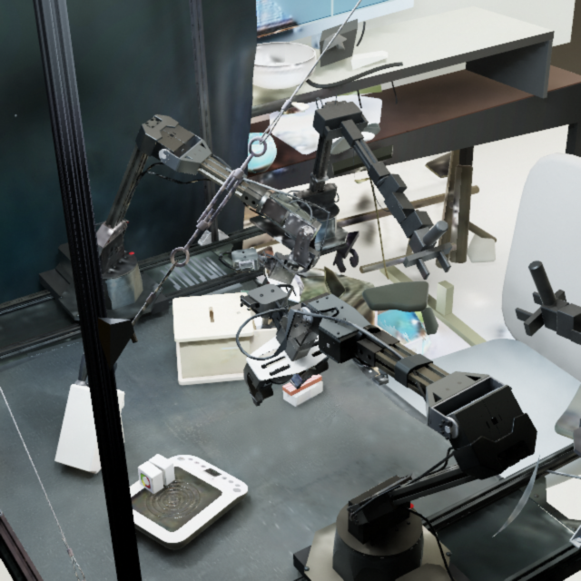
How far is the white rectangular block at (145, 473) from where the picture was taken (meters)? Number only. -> 1.63
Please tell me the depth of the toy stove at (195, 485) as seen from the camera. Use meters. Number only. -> 1.65
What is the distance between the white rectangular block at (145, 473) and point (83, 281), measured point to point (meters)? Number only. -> 0.80
